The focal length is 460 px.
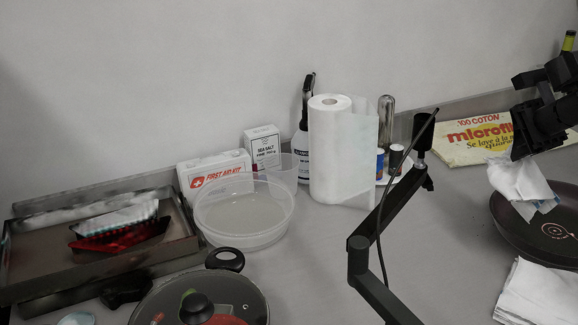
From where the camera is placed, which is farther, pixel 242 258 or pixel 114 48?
pixel 114 48

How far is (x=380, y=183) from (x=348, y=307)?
0.456 meters

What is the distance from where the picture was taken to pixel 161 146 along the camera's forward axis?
1259 mm

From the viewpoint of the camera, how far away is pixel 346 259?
1.077m

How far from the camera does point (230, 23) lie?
1.180 m

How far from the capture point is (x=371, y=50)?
1382 millimetres

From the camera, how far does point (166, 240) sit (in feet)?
3.567

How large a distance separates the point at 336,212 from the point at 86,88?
70.5 cm

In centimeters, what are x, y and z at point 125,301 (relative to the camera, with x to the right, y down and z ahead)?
(-35.0, 29.7, 98.3)

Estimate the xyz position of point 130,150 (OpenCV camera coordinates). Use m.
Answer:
(-0.423, -0.031, 1.230)

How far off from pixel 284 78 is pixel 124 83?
43.1 centimetres

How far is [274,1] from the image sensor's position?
119.8cm

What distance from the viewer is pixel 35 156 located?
1140 millimetres

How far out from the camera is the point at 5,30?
99.5cm

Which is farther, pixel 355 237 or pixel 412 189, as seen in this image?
pixel 412 189

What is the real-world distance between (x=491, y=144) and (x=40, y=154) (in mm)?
1332

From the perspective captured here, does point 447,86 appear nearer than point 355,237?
No

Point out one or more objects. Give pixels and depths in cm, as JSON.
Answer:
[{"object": "crumpled white towel", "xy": [534, 189], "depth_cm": 92.0}, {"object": "clear plastic bowl", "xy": [244, 202], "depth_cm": 125.2}, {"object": "paper towel roll", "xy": [353, 125], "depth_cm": 113.1}]
